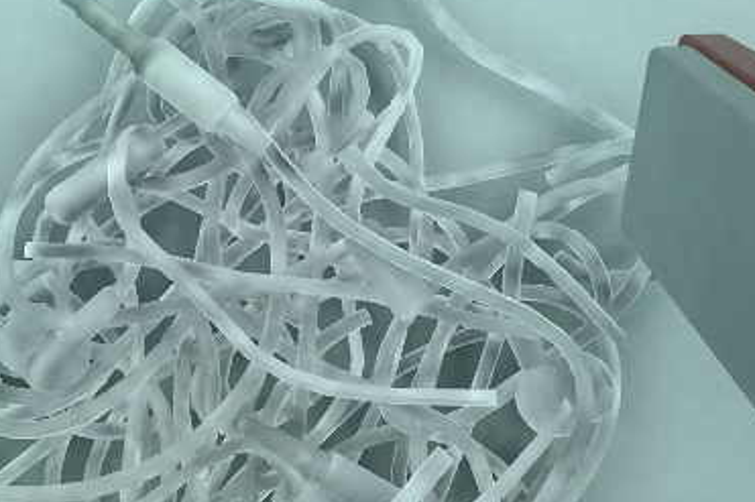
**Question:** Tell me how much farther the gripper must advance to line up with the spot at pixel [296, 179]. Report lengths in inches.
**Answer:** 1.1 inches

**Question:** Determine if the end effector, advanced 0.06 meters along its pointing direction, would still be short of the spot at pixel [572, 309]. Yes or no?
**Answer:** No

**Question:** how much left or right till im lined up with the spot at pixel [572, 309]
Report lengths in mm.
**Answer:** Right by 46 millimeters

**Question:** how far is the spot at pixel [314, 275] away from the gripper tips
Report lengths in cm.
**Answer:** 5.2 centimeters

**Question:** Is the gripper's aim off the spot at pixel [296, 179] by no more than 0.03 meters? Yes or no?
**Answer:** Yes

